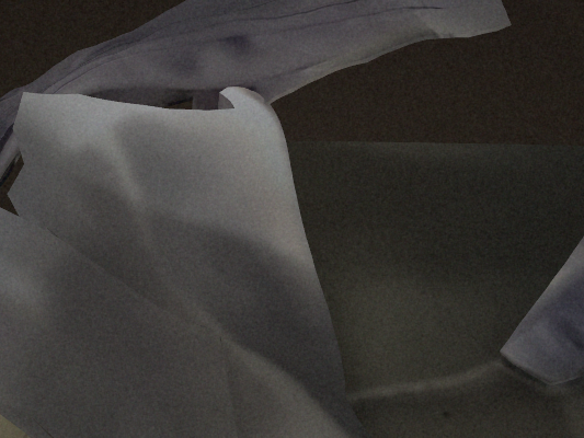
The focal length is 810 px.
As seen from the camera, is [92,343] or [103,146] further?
[103,146]

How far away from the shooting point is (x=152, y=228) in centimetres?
17.6

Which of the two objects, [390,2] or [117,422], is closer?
[117,422]

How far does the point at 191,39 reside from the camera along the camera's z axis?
0.256 meters

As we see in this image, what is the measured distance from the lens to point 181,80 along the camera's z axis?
0.242 m

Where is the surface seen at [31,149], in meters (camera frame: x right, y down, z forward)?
(-0.050, -0.013, 0.157)

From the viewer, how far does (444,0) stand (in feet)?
0.751

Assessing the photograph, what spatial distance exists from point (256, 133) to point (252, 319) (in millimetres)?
52

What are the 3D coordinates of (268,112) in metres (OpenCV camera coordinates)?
(-0.006, -0.028, 0.216)

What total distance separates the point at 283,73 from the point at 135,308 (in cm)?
9.1

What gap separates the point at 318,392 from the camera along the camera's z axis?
17.5 centimetres

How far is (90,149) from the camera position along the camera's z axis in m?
0.174

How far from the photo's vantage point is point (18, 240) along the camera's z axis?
148mm

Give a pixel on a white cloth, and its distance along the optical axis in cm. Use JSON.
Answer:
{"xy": [110, 299], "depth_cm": 15.5}

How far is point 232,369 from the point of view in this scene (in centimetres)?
16.0

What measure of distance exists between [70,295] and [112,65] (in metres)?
0.127

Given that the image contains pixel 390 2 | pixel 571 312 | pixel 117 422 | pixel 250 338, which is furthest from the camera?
pixel 390 2
